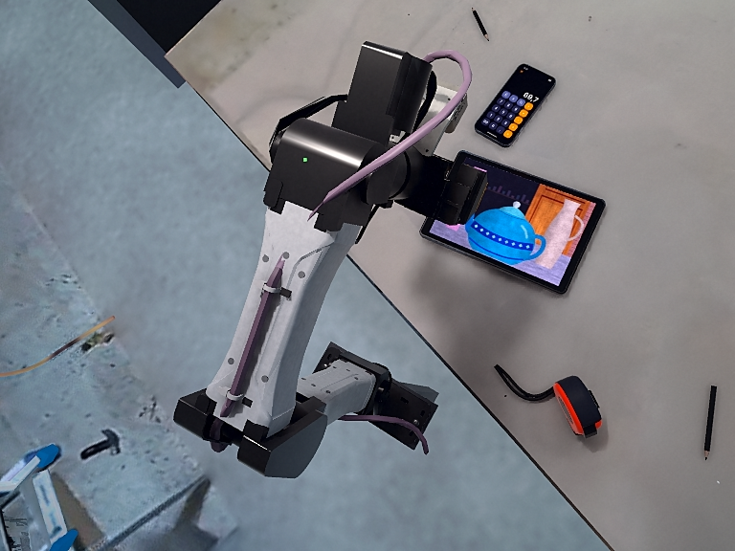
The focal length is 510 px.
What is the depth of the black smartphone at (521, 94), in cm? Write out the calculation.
Physical size ~ 15.4 cm
Edges: (489, 139), (540, 70)
Size in the image = sqrt((540 - 489)**2 + (139 - 70)**2) = 86 px
Depth = focal length * physical size / size in the image = 510 * 15.4 / 86 = 91.3 cm
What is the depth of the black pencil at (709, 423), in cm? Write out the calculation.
Physical size ~ 10.5 cm
Edges: (705, 459), (714, 385)
Size in the image = sqrt((714 - 705)**2 + (459 - 385)**2) = 75 px
Depth = focal length * physical size / size in the image = 510 * 10.5 / 75 = 71.4 cm
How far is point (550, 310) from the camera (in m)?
0.814
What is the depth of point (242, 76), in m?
1.057
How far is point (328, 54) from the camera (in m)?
1.021
